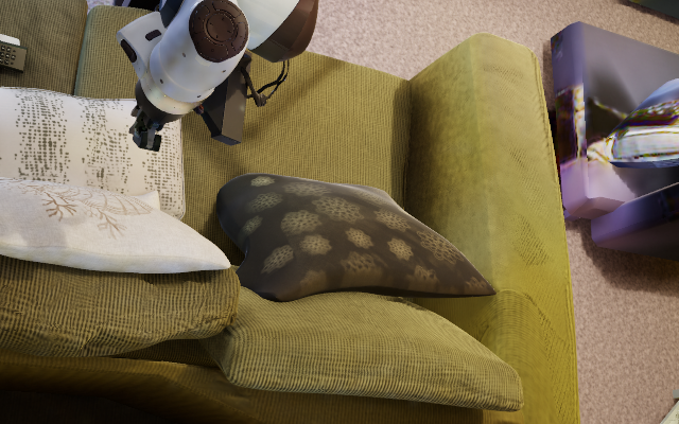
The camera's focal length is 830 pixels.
Prompt: What is the distance between the camera and the white cushion seen at <108, 242>? Measure in feet.
Response: About 4.1 ft.

Prompt: Is the camera closer to the black remote control seen at <14, 52> than to point <452, 125>? Answer yes or no.
Response: Yes.

Prompt: I want to know how far the dark flower patterned pillow seen at <376, 245> is from the white cushion seen at <108, 242>. Measure in feet.
Response: About 1.9 ft.

